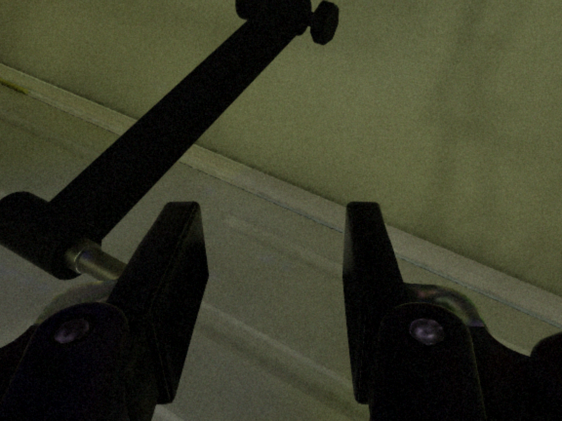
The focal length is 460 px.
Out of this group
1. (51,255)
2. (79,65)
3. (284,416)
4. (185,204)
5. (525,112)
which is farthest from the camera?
(79,65)

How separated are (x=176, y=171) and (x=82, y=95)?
1.395 ft

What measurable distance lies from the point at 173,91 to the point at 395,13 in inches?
22.49

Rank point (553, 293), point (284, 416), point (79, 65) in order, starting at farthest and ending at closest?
point (79, 65) → point (553, 293) → point (284, 416)

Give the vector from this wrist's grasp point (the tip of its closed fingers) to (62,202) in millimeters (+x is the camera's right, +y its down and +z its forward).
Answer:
(-102, -10, 116)

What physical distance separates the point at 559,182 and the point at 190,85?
0.639 metres

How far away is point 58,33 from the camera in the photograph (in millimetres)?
1083

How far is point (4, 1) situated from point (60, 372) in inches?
53.46

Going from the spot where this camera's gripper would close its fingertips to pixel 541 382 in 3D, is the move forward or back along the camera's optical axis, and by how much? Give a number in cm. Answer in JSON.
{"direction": "back", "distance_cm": 5.3}

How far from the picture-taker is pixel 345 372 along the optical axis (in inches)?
19.61

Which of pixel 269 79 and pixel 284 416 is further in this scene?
pixel 269 79

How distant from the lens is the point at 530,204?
71.6cm

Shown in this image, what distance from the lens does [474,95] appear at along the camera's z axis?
70.4 cm

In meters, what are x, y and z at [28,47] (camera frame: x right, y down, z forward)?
(-0.615, -0.399, 1.144)

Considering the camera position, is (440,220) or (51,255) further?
(440,220)

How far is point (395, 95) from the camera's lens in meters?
0.762

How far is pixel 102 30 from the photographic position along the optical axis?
1017mm

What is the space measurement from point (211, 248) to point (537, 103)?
53.0 cm

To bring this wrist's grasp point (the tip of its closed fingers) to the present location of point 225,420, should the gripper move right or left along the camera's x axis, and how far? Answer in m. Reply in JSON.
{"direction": "left", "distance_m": 0.048}

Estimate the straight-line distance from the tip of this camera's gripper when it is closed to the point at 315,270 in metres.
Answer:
0.574

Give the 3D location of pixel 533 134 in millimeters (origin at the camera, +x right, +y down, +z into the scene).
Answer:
(387, -116, 682)

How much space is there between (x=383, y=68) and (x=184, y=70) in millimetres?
420

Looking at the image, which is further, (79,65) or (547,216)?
(79,65)

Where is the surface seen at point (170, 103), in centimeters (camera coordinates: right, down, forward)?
(-6.2, -6.0, 26.1)

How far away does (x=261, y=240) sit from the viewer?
0.722m

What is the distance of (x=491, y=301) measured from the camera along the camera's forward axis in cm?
68.3

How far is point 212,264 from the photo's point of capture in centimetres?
62.5
